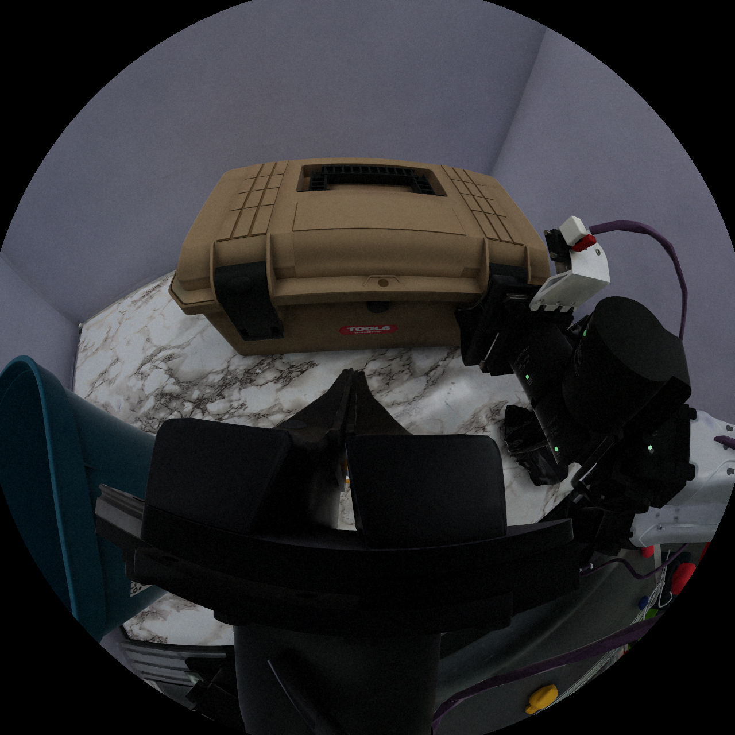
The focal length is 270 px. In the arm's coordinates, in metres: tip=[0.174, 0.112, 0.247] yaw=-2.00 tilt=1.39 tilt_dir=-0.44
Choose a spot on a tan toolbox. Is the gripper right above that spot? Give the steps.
Tan toolbox: at (412, 266)
Spot straight below the gripper: (348, 432)
Error right in the picture ≈ 0.050 m
Error up in the picture ≈ 0.121 m
Picture right, in the arm's axes = (cos(yaw), sin(yaw)) = (cos(-2.00), sin(-2.00)) = (-0.416, -0.909)
Picture up, in the arm's axes = (-sin(yaw), cos(yaw)) = (0.909, -0.416)
Move = error right · picture right + error up · picture up = 0.050 · (-0.416, -0.909) + 0.121 · (0.909, -0.416) = (0.089, -0.096) m
Target = tip + move = (0.174, 0.112) + (0.089, -0.096) = (0.263, 0.016) m
Length of the move = √(0.089² + (-0.096)²) = 0.131 m
Lined up (within 0.02 m)? 0.131 ≥ 0.02, so no
